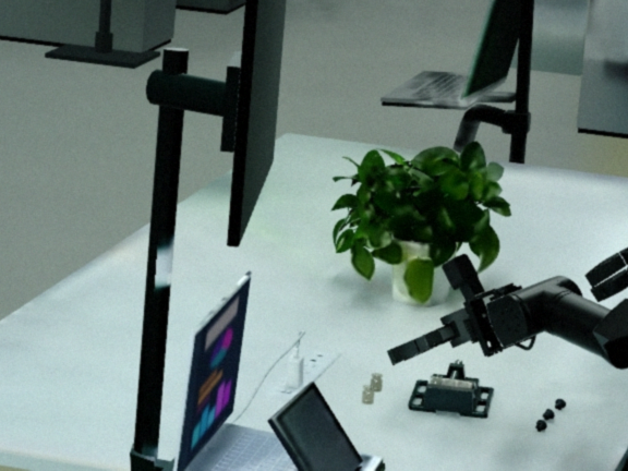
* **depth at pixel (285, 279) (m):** 5.25
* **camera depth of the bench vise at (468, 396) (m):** 4.49
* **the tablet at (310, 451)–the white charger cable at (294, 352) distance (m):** 0.82
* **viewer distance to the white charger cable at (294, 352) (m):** 4.56
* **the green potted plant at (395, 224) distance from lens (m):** 5.05
